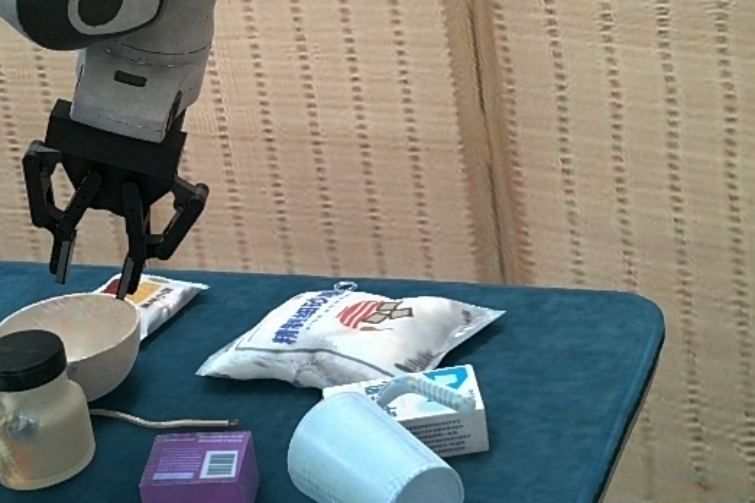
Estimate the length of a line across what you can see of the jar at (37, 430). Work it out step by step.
Real span ≈ 7.5 cm
Opposite edges: (26, 390), (52, 484)
Span in the image = √((52 − 26)² + (484 − 390)²) = 98 px
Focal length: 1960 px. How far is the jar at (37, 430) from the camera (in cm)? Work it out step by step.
Distance = focal length × real span / span in the image = 1960 × 7.5 / 98 = 150.0 cm
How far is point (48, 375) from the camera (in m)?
1.430
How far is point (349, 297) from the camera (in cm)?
157.4
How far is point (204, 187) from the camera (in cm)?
140.4
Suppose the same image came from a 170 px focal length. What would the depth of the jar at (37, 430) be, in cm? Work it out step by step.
Distance = focal length × real span / span in the image = 170 × 7.5 / 98 = 13.0 cm
